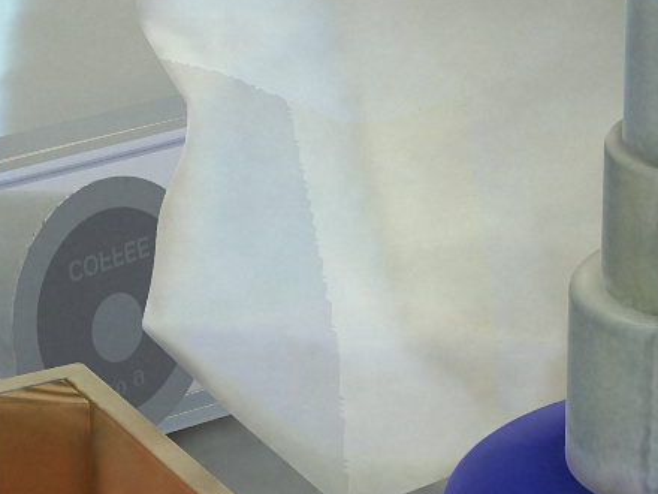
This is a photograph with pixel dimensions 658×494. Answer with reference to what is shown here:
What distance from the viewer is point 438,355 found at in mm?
521

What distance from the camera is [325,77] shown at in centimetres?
54.5

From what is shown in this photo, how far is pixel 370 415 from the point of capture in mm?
518

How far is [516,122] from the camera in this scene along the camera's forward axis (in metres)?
0.534

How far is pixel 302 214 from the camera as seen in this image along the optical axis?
52.7 cm

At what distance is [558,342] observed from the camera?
0.518 meters

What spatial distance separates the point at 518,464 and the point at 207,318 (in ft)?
0.595

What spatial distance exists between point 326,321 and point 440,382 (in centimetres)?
1.9

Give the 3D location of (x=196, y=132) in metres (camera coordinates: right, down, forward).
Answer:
(-0.020, -0.017, 0.527)

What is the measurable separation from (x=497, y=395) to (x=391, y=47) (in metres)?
0.060

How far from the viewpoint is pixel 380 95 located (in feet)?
1.782

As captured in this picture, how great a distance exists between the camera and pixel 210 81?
53.6cm

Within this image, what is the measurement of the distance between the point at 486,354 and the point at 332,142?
0.139ft

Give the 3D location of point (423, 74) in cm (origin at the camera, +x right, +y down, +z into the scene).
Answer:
(1.4, -2.6, 54.4)

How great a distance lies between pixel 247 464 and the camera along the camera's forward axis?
0.654 m

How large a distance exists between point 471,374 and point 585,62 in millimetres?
51

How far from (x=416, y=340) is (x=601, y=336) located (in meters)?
0.210

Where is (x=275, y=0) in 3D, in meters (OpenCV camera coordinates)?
(-0.008, -0.038, 0.553)
